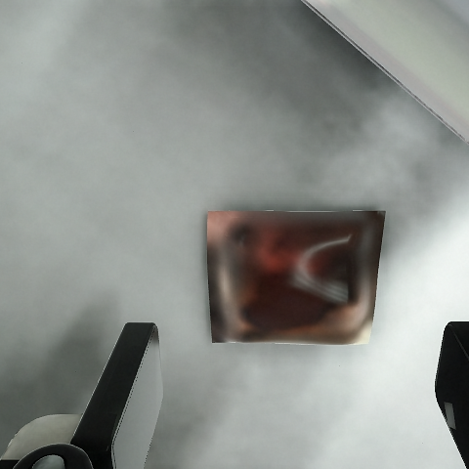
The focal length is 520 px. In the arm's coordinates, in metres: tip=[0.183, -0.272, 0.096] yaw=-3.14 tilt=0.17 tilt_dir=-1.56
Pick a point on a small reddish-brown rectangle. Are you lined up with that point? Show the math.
Small reddish-brown rectangle: pixel (325, 259)
Spot straight below the gripper: (293, 296)
Gap right in the image ≈ 0.009 m
Gap up in the image ≈ 0.012 m
Image right, in the arm's axes = (cos(yaw), sin(yaw)) = (cos(-3.14), sin(-3.14)) = (-1.000, -0.002)
Image up, in the arm's axes = (-sin(yaw), cos(yaw)) = (0.002, -1.000)
Move = gap right × image right + gap up × image up = 0.009 × (-1.000, -0.002) + 0.012 × (0.002, -1.000) = (-0.009, -0.012) m
Target = tip + move = (0.183, -0.272) + (-0.009, -0.012) = (0.174, -0.284) m
Distance to move = √((-0.009)² + (-0.012)²) = 0.015 m
Lined up (within 0.02 m)? 0.015 < 0.02, so yes
